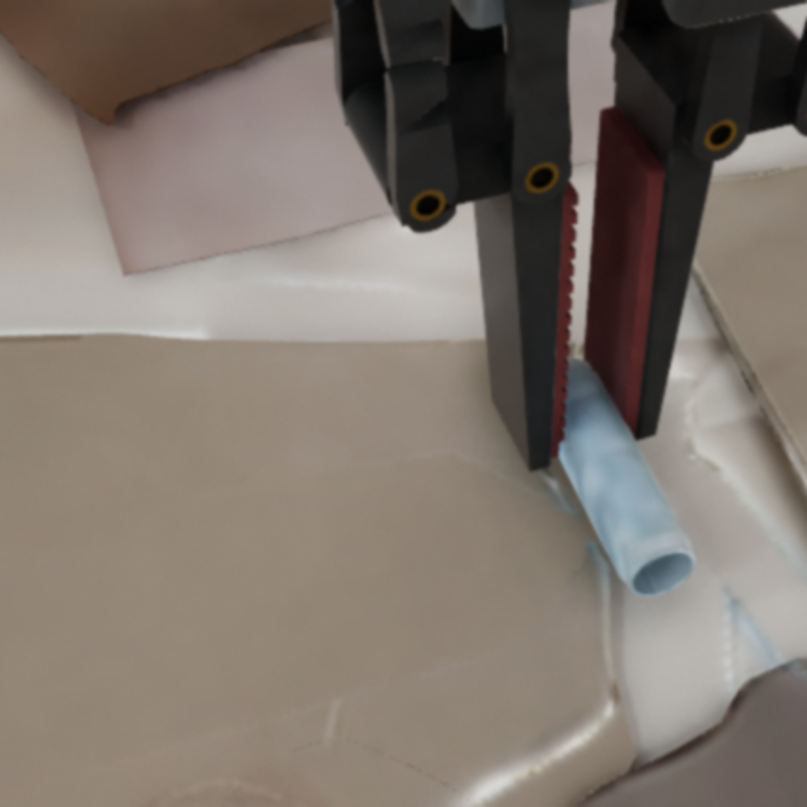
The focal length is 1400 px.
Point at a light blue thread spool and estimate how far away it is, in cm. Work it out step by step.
Position in the image: (632, 497)
Endpoints: (579, 496), (646, 460)
Span in pixels = sqrt((646 - 579)^2 + (496 - 460)^2) = 76 px
Real span ≈ 1.5 cm
Distance from the camera = focal length * real span / span in pixels = 1400 * 1.5 / 76 = 27.6 cm
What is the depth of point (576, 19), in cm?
43.9
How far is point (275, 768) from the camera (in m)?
0.262
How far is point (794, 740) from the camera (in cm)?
26.4
